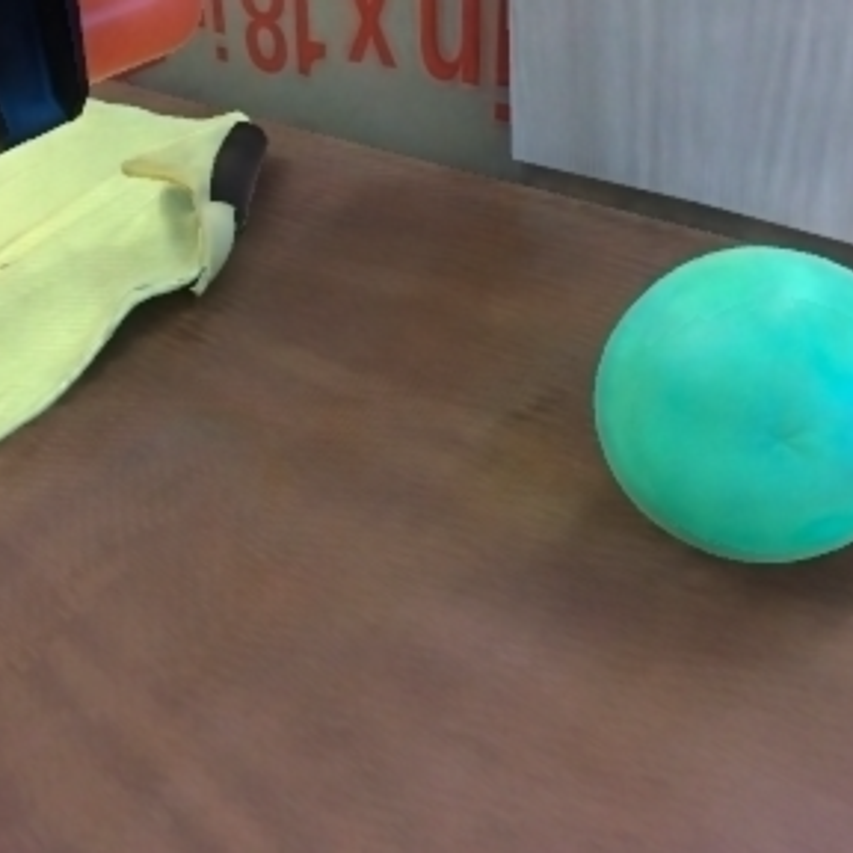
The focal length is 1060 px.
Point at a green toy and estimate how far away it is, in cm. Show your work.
Position in the image: (700, 430)
Opposite edges: (765, 246), (765, 562)
Span in pixels = 562 − 246 = 316 px
True span ≈ 3.8 cm
Depth = focal length × true span ÷ span in pixels = 1060 × 3.8 ÷ 316 = 12.7 cm
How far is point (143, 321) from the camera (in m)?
0.229
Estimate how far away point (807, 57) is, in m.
0.189
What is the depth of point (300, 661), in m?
0.145
